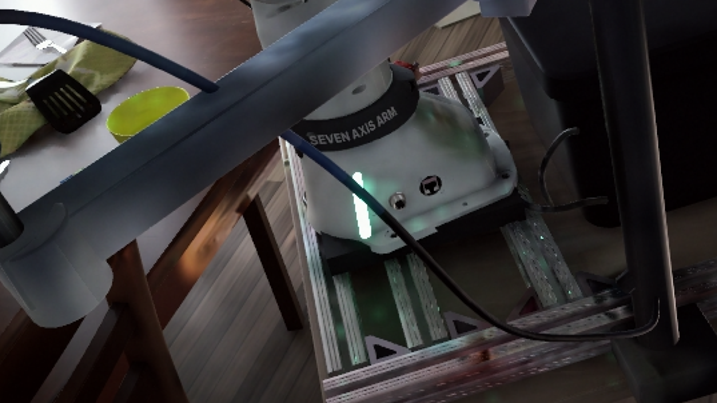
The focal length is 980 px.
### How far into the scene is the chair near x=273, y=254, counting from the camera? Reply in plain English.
6.6 ft from the camera.

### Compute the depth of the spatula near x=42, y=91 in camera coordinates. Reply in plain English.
The spatula near x=42, y=91 sits about 4.8 ft away.

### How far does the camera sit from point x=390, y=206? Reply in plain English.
Maybe 3.2 ft.

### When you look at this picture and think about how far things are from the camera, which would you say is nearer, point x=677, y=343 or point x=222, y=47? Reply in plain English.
Point x=677, y=343, by the look of it.

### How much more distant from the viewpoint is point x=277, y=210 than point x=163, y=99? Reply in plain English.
Point x=277, y=210 sits 3.6 ft further back.

